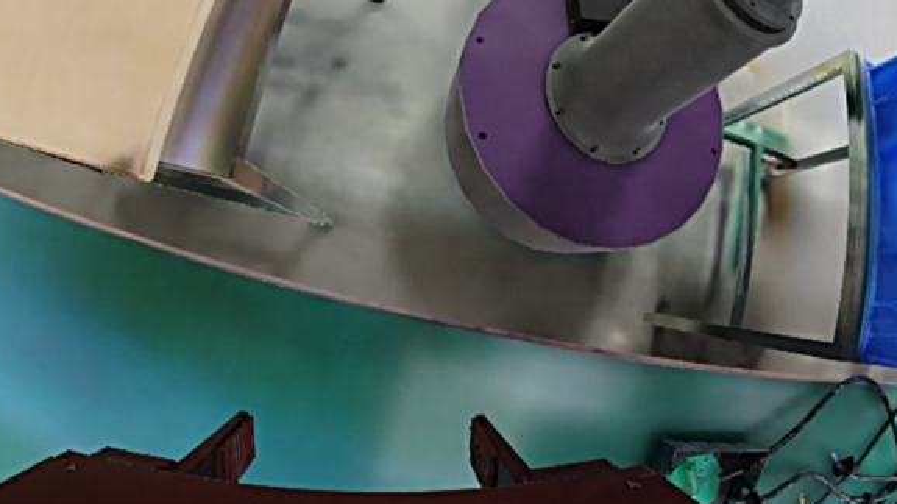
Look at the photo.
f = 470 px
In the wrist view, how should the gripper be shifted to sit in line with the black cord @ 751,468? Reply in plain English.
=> That's 252 mm right and 71 mm down.
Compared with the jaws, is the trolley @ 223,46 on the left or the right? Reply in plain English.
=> Should be left.
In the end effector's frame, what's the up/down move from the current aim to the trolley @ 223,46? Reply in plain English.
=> That's 294 mm up, gripper frame.
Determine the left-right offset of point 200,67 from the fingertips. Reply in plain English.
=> Should be 180 mm left.
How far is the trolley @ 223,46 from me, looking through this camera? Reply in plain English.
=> The trolley @ 223,46 sits about 453 mm away.
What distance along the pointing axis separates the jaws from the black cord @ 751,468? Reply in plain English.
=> Close to 35 mm.
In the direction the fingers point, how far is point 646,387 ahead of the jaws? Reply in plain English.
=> About 66 mm.
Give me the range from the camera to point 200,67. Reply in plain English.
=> The depth is 450 mm.
